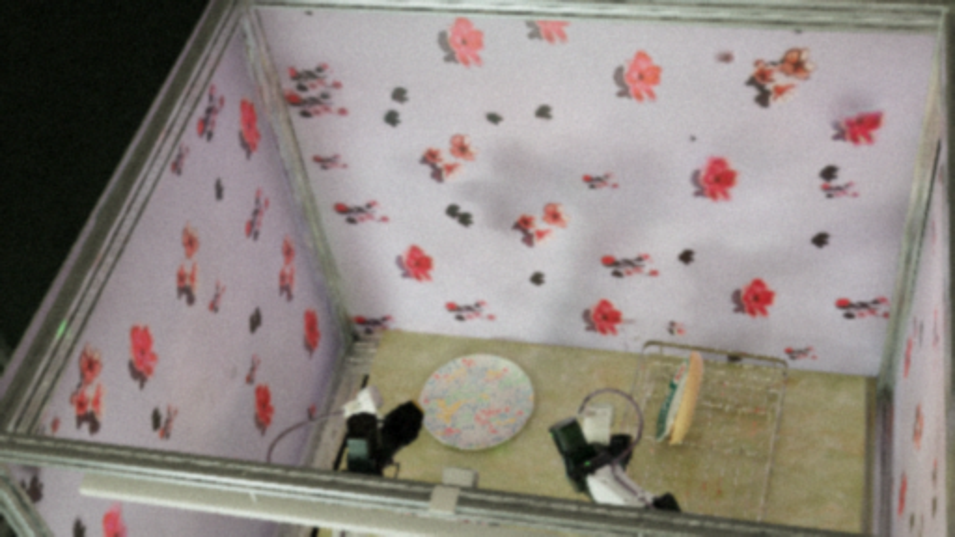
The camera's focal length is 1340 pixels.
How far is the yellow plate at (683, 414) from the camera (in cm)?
268.0
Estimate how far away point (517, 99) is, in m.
2.492
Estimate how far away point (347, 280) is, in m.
2.999
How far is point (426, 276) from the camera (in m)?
2.932
